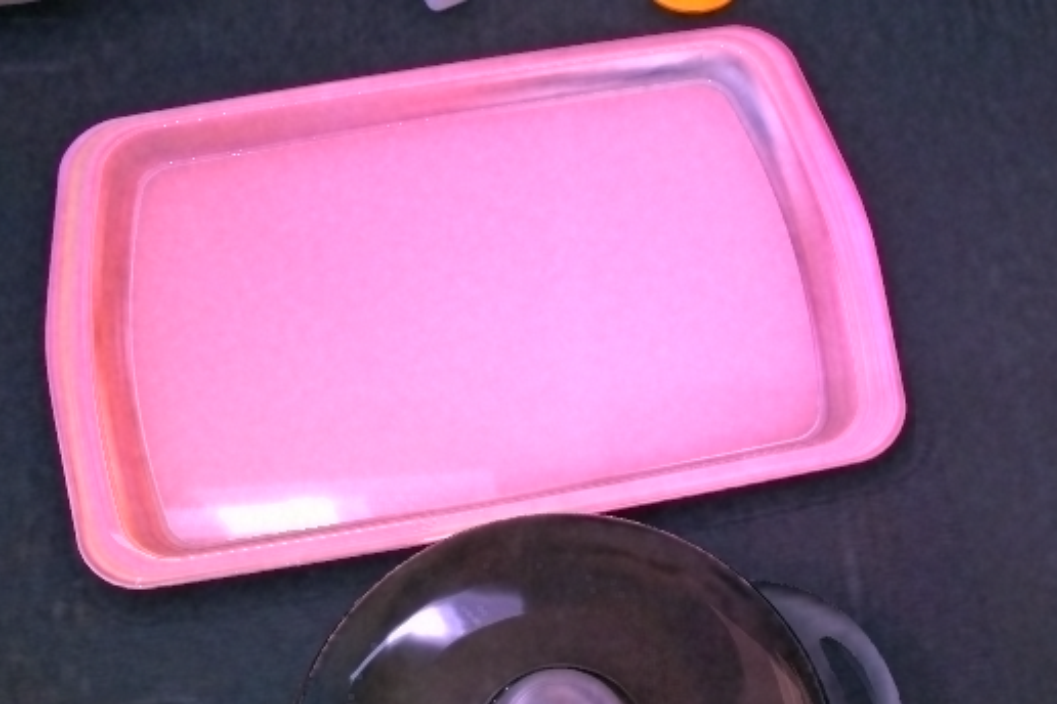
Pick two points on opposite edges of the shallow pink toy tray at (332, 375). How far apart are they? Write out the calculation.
Actual size ≈ 22.8 cm
Edges: (47, 368), (870, 231)
Size in pixels = sqrt((870 - 47)^2 + (368 - 231)^2) = 834 px
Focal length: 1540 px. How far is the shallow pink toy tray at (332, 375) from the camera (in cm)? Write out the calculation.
Depth = focal length * actual size / size in pixels = 1540 * 22.8 / 834 = 42.1 cm
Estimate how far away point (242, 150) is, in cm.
45.4
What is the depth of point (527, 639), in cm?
31.6
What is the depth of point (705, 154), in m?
0.45
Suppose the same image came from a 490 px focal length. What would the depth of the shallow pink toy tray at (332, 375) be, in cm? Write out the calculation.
Depth = focal length * actual size / size in pixels = 490 * 22.8 / 834 = 13.4 cm
